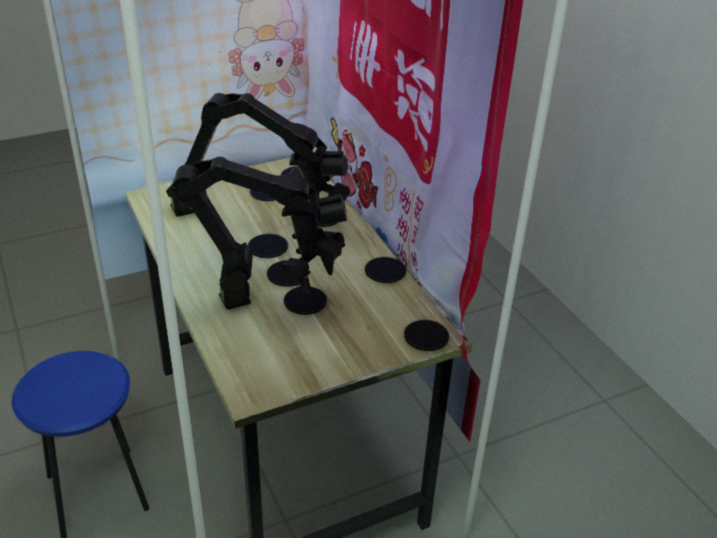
Camera-wise, the black round coaster at pixel (271, 245) or pixel (580, 358), which is closer? The black round coaster at pixel (271, 245) is nearer.
The black round coaster at pixel (271, 245) to pixel (420, 220), how far (centimetres)? Around 47 cm.
In the actual world, pixel (369, 153) is how far from pixel (415, 511) (centimetres)? Roughly 108 cm.
Estimate depth: pixel (420, 220). (Unit: centimetres) That's 203 cm.
Is the camera closer to pixel (369, 153) than to pixel (653, 361)? Answer yes or no. yes
